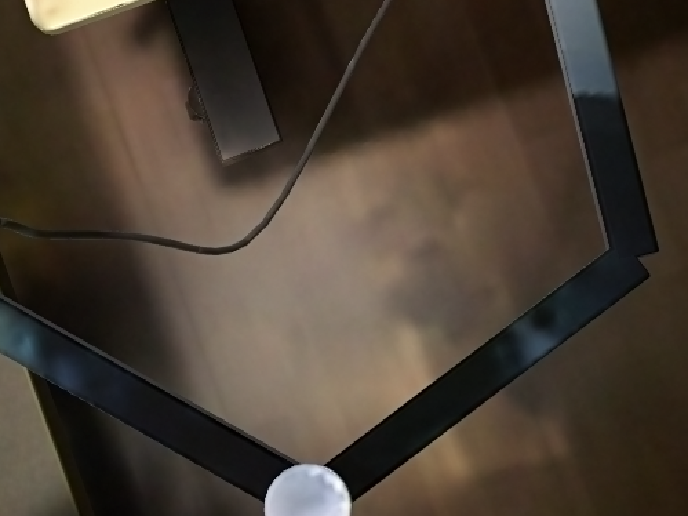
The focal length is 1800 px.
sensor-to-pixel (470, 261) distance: 2.2 m
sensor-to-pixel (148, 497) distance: 2.2 m
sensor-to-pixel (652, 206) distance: 2.1 m
